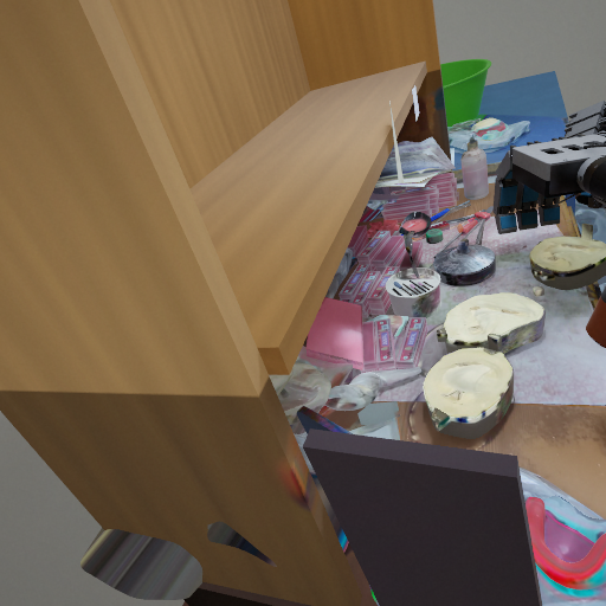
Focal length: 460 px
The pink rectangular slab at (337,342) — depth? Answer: 0.601 m
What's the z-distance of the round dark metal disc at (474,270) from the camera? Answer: 0.702 m
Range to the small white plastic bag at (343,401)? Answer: 0.523 m
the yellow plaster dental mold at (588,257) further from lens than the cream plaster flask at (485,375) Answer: Yes
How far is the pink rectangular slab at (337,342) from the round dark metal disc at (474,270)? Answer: 0.257 m
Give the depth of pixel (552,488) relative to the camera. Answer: 0.414 m
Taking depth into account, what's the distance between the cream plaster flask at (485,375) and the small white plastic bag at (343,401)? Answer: 0.158 m
